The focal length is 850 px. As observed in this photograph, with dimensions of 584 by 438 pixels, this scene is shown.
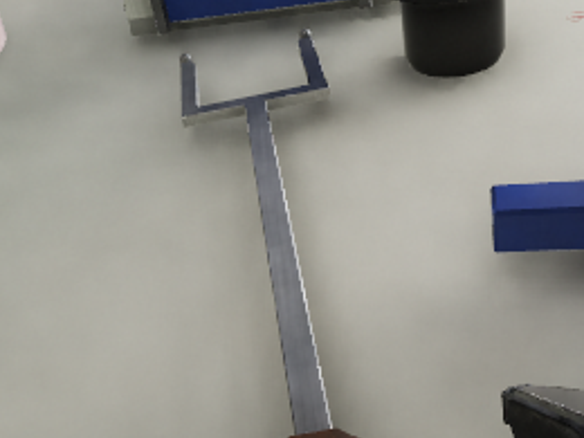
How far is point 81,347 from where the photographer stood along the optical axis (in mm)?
206

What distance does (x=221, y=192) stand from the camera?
254mm

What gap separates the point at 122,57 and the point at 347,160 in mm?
138

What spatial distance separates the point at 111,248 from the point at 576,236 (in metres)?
0.12

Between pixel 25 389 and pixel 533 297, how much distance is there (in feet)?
0.39

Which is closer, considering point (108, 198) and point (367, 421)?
point (367, 421)

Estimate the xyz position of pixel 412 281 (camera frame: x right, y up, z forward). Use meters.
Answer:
(0.029, -0.015, 0.208)

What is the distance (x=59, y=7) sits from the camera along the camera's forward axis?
0.42 metres

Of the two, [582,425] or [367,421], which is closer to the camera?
[582,425]

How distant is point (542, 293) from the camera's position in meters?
0.20

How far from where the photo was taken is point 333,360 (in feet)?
0.62

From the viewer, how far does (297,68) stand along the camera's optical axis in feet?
1.03

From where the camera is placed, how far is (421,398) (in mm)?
177

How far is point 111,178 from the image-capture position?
27.1 cm

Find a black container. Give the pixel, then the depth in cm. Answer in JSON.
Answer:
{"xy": [441, 48], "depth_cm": 28.2}

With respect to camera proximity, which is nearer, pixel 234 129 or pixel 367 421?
pixel 367 421

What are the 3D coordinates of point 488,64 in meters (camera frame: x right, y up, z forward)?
(0.065, 0.051, 0.288)
